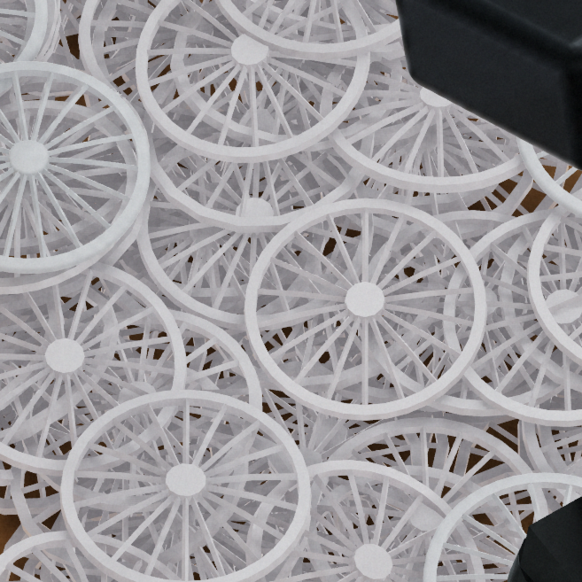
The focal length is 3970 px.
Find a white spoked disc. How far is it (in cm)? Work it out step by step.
Location: (179, 481)
Edge pixels: (60, 493), (310, 493)
Size in the image = 310 - 60 = 250 px
Actual size ~ 5.2 cm
Distance = focal length * actual size / size in the image = 3970 * 5.2 / 250 = 82.6 cm
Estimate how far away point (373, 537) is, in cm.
83.6
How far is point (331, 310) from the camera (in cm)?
84.7
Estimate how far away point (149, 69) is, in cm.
89.0
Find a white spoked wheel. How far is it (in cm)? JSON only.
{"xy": [235, 40], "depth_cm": 87.1}
